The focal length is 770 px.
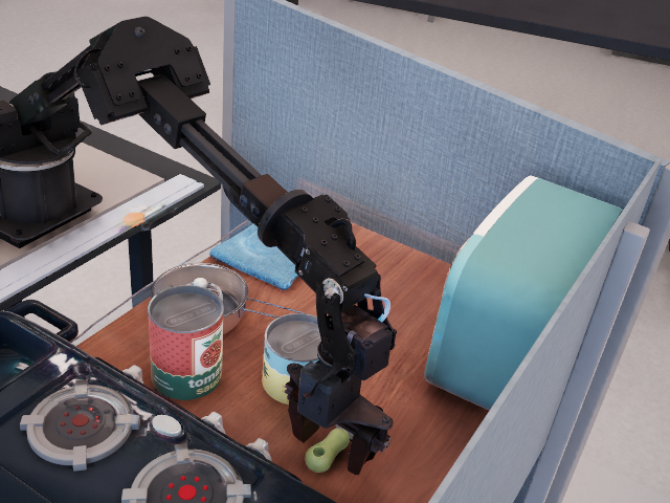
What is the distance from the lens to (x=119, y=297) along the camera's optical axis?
1937mm

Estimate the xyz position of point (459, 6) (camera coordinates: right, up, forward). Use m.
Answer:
(0.281, 0.553, 1.753)

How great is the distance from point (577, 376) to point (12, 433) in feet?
1.69

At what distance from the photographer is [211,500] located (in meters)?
0.56

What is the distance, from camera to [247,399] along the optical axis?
2.322 ft

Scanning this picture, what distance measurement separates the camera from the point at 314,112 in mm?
1078

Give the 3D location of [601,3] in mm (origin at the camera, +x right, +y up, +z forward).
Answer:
(650, 604, 1890)

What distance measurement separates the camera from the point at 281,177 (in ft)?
3.88

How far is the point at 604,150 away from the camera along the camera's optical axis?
0.79 metres

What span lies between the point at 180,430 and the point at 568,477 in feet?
1.90

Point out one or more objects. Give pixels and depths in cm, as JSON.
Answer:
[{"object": "tomato sauce can", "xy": [193, 345], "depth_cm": 66.4}]

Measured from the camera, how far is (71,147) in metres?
0.83

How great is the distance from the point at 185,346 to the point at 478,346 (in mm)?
252

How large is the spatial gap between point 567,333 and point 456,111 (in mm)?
372

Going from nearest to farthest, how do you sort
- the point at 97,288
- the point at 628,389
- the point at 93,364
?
the point at 93,364 < the point at 628,389 < the point at 97,288

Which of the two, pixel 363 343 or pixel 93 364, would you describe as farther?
pixel 93 364

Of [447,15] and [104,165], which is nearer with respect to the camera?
[104,165]

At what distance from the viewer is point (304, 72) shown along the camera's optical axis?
41.91 inches
